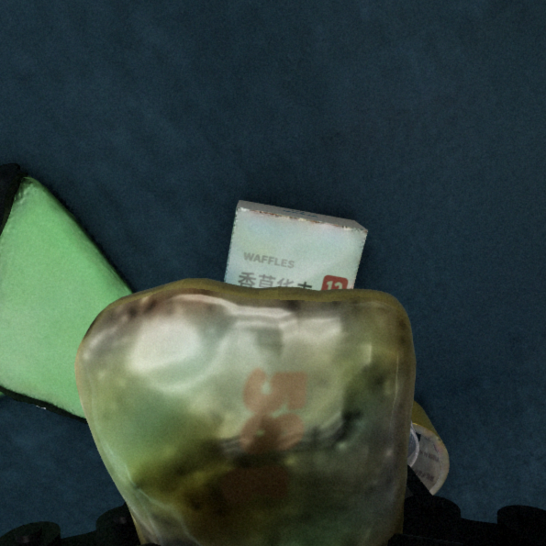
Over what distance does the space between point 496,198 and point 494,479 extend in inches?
10.91

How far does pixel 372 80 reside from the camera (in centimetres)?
37.1

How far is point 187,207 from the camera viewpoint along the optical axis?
0.390 metres

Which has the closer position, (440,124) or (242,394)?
(242,394)

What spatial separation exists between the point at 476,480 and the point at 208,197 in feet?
1.239

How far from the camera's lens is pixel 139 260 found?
1.309 ft

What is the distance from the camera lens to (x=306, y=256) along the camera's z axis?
1.150 ft

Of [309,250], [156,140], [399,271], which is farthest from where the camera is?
[399,271]

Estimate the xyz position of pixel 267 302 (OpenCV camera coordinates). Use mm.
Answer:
(-1, 5, 75)

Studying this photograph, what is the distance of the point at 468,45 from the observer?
0.367 meters

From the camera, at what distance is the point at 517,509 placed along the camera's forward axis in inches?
3.76

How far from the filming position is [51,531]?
9.5 centimetres

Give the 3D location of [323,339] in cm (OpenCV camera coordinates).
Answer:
(0.8, 1.0, 7.3)

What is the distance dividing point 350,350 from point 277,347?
11 millimetres

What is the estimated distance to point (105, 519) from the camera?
0.325ft

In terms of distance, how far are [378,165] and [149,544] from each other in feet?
1.148

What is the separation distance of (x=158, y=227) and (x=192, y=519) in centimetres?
33.6

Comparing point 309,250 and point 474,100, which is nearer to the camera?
point 309,250

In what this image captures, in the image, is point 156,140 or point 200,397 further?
point 156,140

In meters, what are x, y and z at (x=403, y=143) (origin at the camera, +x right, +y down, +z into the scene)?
(0.102, -0.102, 0.383)

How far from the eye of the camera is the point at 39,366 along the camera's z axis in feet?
1.275

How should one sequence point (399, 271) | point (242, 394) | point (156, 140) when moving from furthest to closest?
point (399, 271)
point (156, 140)
point (242, 394)
